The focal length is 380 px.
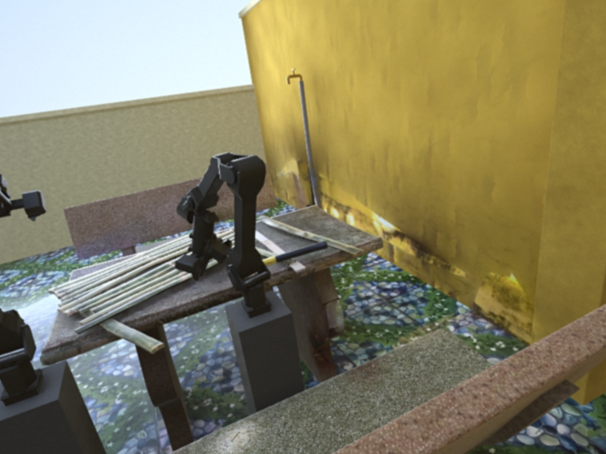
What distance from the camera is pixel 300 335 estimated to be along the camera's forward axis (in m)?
1.597

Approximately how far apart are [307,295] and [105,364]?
3.730ft

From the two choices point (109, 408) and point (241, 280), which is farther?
point (109, 408)

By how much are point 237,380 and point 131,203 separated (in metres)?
1.068

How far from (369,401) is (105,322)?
705 mm

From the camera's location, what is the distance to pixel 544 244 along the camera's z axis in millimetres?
1221

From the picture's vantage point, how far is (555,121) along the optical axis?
3.590ft

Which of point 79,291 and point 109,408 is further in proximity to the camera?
point 109,408

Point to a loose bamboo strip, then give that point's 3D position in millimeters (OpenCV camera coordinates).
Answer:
(280, 225), at (-91, -8, 1522)

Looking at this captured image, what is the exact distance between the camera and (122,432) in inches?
56.47

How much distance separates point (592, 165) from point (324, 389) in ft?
3.058

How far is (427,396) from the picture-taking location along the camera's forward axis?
91.4 cm

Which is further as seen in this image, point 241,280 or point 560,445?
point 560,445

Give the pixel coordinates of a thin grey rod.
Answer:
(311,161)

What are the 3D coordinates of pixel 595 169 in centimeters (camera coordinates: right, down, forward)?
(78.6, -15.6, 102.7)

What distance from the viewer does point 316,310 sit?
1.382 m

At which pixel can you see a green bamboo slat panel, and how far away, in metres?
[97,316], 1.014 metres

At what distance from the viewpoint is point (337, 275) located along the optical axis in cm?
236.2

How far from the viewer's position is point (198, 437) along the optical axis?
1.362m

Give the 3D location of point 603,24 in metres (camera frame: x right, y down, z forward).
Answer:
(0.730, -0.493, 0.930)
